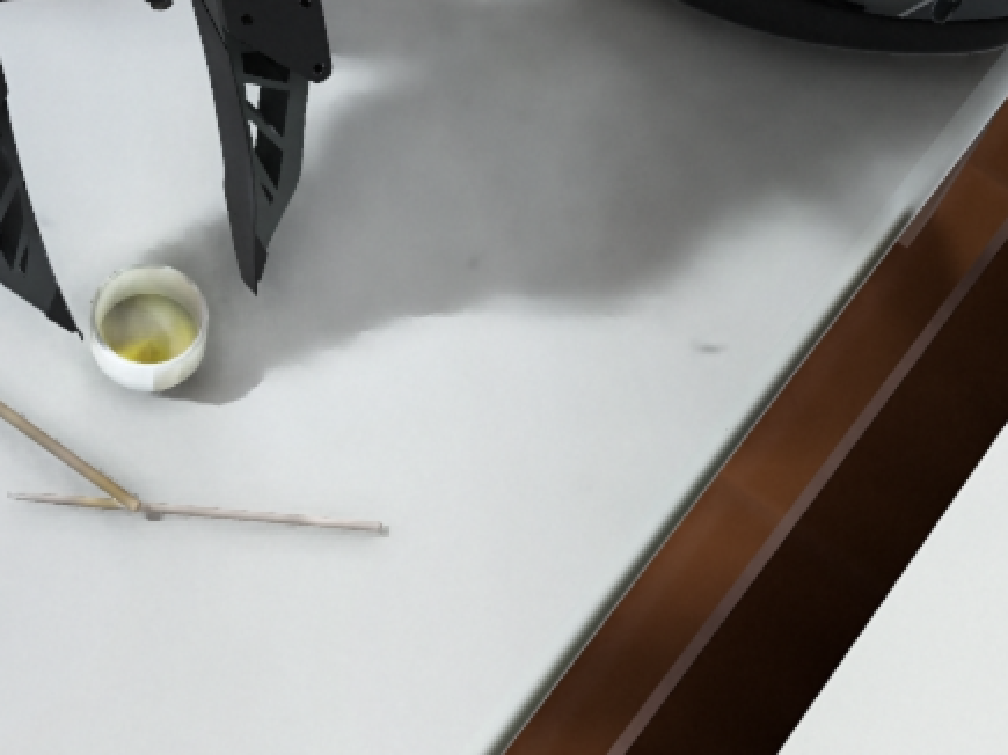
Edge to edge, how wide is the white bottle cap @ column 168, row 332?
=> 3.1 centimeters
